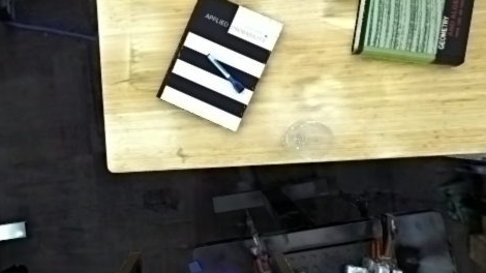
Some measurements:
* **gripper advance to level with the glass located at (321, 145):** 0.348 m.
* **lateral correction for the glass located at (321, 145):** Right.
